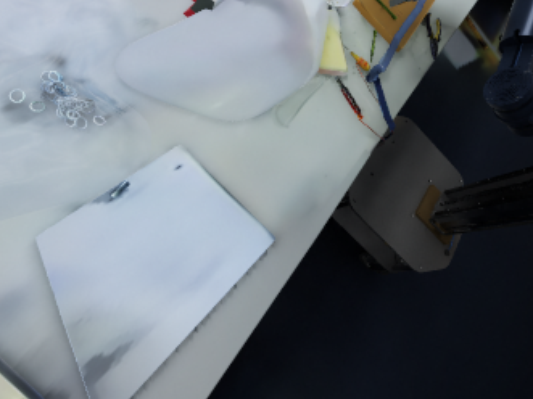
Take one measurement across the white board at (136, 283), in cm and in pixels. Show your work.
Real span ≈ 23.6 cm
Edges: (67, 216), (189, 334)
Apparent span = √((189 - 67)² + (334 - 216)²) = 170 px
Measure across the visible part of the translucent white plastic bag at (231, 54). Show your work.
Real span ≈ 20.3 cm
Edges: (209, 9), (260, 113)
Apparent span = √((260 - 209)² + (113 - 9)²) = 116 px
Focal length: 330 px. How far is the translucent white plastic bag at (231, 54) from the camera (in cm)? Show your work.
Distance from the camera = focal length · real span / apparent span = 330 · 20.3 / 116 = 57.8 cm
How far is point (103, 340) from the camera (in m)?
0.434
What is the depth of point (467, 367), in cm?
173.3
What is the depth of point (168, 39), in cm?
56.6
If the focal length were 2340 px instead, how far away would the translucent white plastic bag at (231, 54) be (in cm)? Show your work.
Distance from the camera = focal length · real span / apparent span = 2340 · 20.3 / 116 = 409.5 cm
